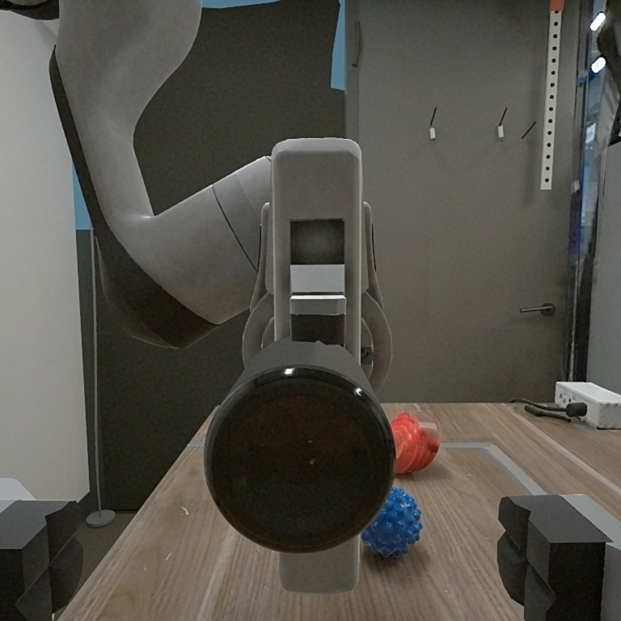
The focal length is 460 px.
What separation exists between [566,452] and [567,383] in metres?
0.246

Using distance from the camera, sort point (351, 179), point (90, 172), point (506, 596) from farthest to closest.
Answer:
point (506, 596), point (90, 172), point (351, 179)

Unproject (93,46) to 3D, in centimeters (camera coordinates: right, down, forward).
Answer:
(-16.0, -19.4, 33.4)

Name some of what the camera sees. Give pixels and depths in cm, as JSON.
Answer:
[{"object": "black bottle", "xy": [323, 476], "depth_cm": 10.8}]

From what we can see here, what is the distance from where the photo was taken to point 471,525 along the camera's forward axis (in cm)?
47.7

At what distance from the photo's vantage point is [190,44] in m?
0.394

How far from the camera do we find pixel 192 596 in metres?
0.376

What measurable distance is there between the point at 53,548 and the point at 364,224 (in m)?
0.204

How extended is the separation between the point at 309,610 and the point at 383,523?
0.093 m

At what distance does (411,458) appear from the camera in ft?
1.890

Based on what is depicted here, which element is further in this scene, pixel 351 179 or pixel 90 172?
pixel 90 172

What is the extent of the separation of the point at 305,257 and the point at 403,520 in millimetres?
313

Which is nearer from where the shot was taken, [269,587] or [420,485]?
[269,587]

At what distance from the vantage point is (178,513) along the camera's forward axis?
505 millimetres

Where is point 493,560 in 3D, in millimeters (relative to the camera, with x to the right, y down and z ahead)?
(169, 230, 419)

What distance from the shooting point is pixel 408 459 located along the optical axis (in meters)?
0.576

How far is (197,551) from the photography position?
0.437 meters

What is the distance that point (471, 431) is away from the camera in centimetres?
75.0
